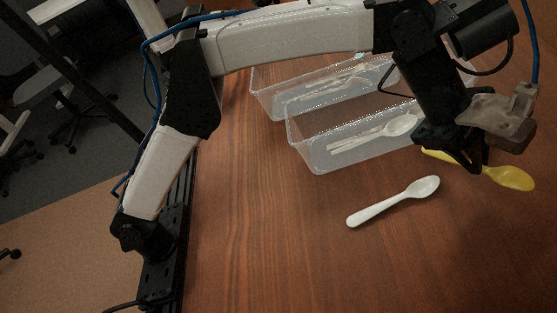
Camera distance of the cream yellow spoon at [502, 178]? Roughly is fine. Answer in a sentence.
It's 49 cm away.
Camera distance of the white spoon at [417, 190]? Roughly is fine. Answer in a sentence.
It's 60 cm away.
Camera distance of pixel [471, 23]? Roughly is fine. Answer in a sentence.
It's 42 cm away.
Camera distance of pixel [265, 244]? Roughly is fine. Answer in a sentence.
It's 66 cm away.
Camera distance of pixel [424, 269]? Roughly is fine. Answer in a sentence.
It's 52 cm away.
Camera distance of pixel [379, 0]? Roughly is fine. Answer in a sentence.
It's 38 cm away.
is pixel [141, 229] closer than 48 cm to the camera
No.
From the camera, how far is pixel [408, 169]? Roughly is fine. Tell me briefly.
Around 64 cm.
